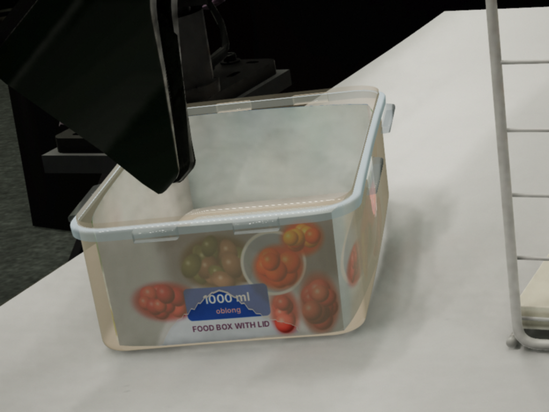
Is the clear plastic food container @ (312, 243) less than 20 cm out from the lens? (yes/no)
No.
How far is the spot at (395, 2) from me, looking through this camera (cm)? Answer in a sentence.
It's about 226.1 cm away.
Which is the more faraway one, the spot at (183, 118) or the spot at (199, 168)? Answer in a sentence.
That's the spot at (199, 168).
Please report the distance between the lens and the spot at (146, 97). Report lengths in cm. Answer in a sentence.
It's roughly 54.2 cm from the lens.
